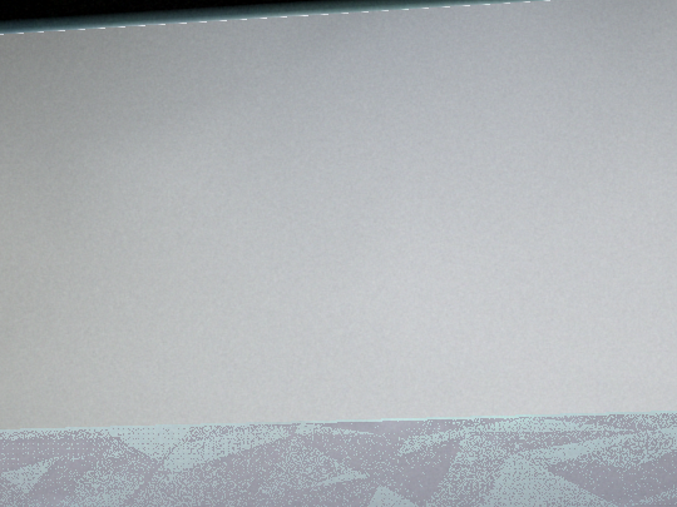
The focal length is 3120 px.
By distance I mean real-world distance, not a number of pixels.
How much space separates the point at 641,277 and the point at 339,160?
0.050m

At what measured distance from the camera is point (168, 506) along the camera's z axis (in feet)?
1.534

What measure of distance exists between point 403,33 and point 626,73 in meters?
0.035

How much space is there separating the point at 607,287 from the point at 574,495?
0.041 meters

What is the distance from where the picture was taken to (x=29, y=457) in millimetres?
496

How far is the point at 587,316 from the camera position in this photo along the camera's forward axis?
48.2cm

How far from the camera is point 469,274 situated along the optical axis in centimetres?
48.5

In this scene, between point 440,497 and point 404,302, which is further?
point 404,302

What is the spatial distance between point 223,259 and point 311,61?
0.036 meters

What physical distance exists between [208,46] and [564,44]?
0.183ft

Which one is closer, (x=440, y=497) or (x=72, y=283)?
(x=440, y=497)

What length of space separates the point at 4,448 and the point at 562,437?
0.091 meters

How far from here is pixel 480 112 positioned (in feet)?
1.563

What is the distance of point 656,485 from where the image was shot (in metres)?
0.454

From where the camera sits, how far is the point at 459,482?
46.4 cm

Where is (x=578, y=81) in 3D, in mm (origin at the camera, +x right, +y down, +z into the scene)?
(36, -26, 471)

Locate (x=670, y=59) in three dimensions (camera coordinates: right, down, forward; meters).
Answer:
(0.050, -0.029, 0.467)

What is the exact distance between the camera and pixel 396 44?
0.476 m

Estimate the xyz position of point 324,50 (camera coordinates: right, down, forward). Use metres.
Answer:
(-0.002, -0.031, 0.479)

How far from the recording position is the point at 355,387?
49.5 centimetres
